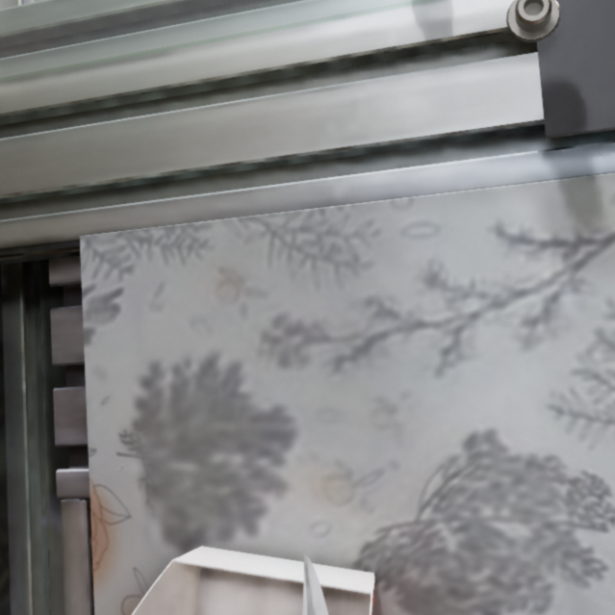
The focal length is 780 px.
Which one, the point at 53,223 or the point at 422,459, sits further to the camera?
the point at 53,223

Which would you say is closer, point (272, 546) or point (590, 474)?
point (590, 474)

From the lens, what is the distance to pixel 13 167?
0.28m

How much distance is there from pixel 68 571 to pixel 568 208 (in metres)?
0.21

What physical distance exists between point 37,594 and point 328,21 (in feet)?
0.83

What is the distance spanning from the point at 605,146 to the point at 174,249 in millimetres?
138

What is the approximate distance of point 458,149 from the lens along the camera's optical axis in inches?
9.74

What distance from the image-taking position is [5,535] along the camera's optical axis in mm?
322

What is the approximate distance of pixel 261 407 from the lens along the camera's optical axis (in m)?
0.25

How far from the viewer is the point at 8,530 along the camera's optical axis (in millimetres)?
324

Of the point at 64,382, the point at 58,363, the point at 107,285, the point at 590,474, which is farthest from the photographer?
the point at 64,382

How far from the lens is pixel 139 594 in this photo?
0.26 m

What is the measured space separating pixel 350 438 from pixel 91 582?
119 millimetres

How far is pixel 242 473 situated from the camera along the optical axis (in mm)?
248

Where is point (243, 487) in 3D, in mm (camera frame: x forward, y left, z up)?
(248, 20, -57)

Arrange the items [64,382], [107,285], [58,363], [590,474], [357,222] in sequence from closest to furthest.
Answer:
1. [590,474]
2. [357,222]
3. [107,285]
4. [58,363]
5. [64,382]

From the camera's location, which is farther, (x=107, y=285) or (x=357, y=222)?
(x=107, y=285)

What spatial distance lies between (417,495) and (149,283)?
0.11 m

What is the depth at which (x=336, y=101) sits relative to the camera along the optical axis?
25.0 centimetres

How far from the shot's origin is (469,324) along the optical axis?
0.23 meters

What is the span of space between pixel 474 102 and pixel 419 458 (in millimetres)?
109

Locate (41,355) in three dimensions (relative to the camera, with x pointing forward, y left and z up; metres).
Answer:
(0.325, 0.111, -0.020)

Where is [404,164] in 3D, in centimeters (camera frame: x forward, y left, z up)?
(25.2, -3.1, 4.6)
